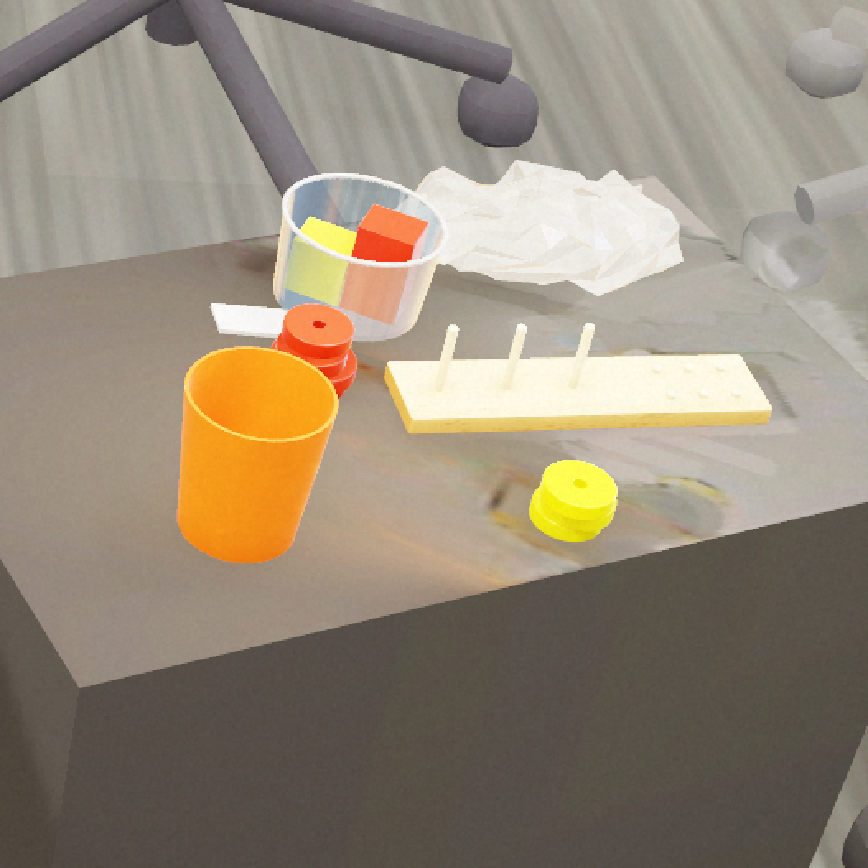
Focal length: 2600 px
1. What's the grasp width for the orange cup seen at (x=262, y=494)?
0.2 feet
2. In this image, is the stacked red rings seen at (x=318, y=333) narrower than 0.17 feet?
yes
3. Is the stacked yellow rings seen at (x=559, y=493) more than 0.2 feet wide, edge to edge?
no
4. Depth to the stacked red rings seen at (x=318, y=333), please.
4.6 feet
5. distance camera the stacked yellow rings seen at (x=559, y=493)
4.4 feet
6. Measure the orange cup seen at (x=262, y=494) for me, longest side.
0.4 feet
